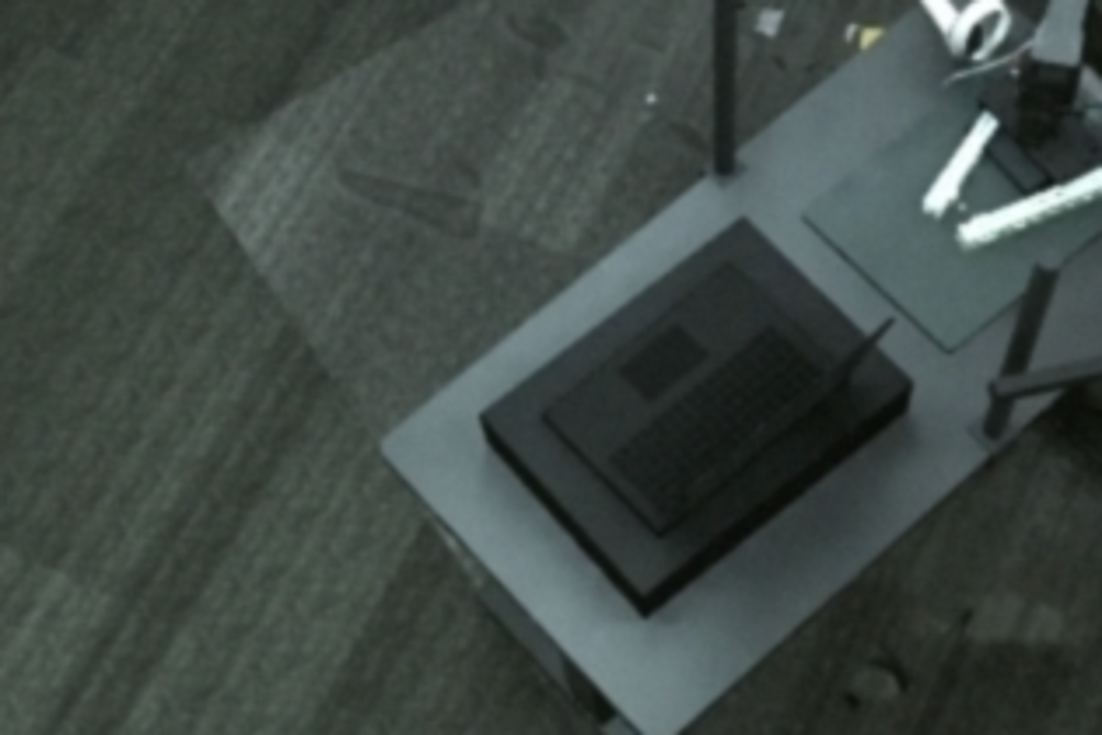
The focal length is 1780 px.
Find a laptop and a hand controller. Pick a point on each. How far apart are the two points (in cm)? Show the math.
Laptop: at (638, 407), depth ≈ 241.7 cm
Hand controller: at (967, 29), depth ≈ 263.2 cm
Offset in the image plane ≈ 75.8 cm
Depth offset = 263.2 − 241.7 = 21.5 cm
Straight-line distance = √(offset in the image plane² + depth offset²) = √(75.8² + 21.5²) = 78.8 cm
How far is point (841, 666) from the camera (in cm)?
315.6
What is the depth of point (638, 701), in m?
2.375
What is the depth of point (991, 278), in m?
2.559
